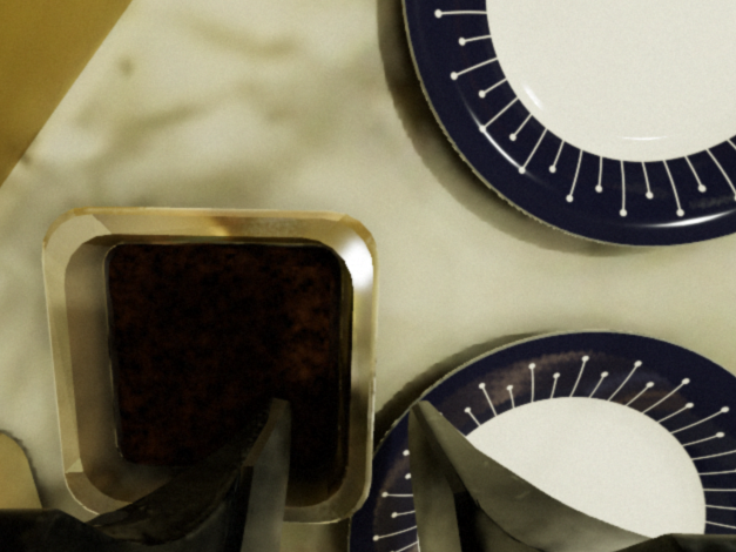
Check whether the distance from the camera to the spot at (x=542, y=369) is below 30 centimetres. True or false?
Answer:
true
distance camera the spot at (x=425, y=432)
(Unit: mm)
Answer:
~115 millimetres
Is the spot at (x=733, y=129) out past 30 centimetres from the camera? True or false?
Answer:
false
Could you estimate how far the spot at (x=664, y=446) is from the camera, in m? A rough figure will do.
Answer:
~0.19 metres
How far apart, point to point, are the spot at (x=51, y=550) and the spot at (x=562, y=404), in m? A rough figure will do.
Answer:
~0.18 metres
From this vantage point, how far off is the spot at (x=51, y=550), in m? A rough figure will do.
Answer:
~0.03 metres
